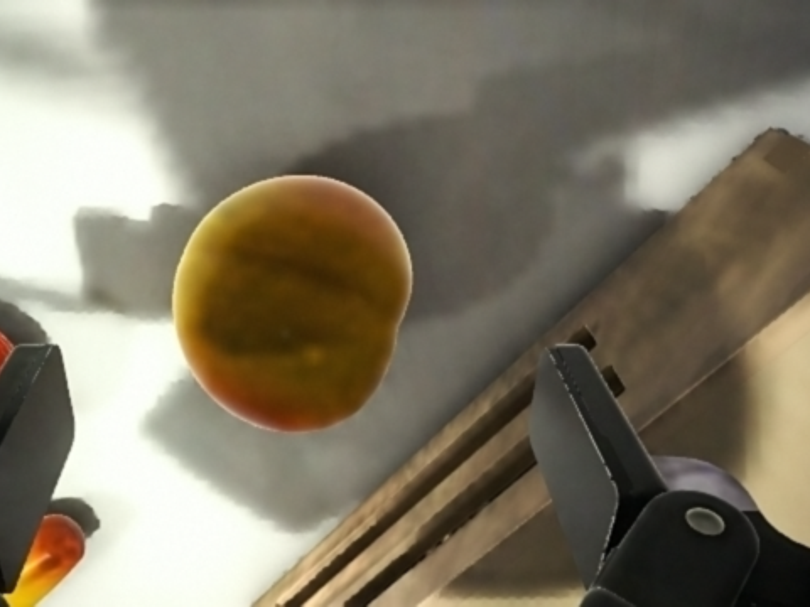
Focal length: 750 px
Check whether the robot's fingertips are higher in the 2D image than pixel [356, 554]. Yep.
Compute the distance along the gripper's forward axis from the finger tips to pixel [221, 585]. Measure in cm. About 6.4 cm.
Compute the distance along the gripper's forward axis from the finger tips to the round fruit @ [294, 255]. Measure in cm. About 1.6 cm.
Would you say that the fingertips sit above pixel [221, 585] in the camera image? Yep.
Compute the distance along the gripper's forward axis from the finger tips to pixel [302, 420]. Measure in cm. About 0.7 cm.
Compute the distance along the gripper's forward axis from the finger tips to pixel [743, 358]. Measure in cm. About 1.2 cm.
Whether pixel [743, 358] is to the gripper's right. Yep.
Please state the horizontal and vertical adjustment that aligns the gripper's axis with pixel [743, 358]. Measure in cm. The gripper should go 9.7 cm to the right and 1.2 cm down.
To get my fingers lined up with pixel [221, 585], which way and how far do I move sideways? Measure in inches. 1.1 in to the left, approximately.
